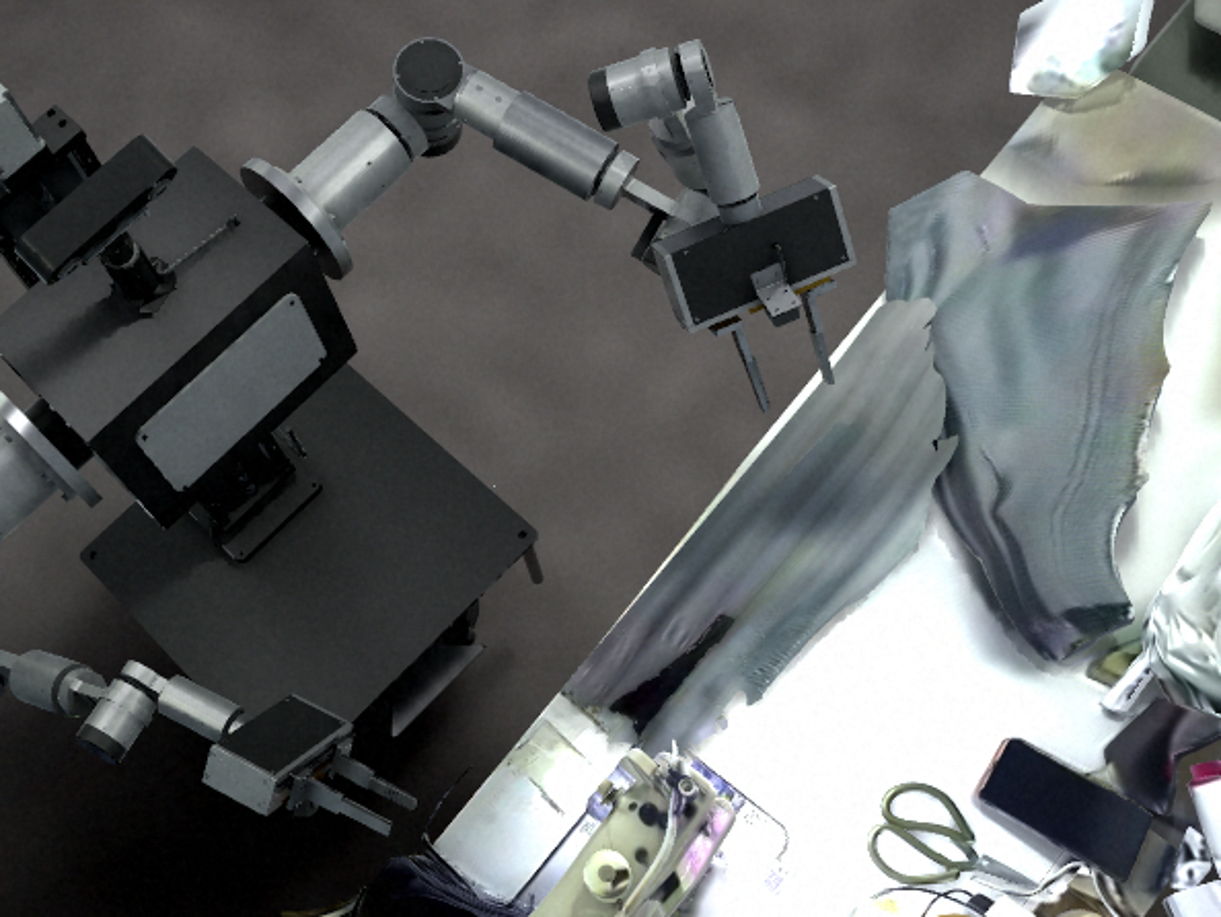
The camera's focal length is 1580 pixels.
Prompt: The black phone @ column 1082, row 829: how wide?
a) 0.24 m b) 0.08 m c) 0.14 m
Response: b

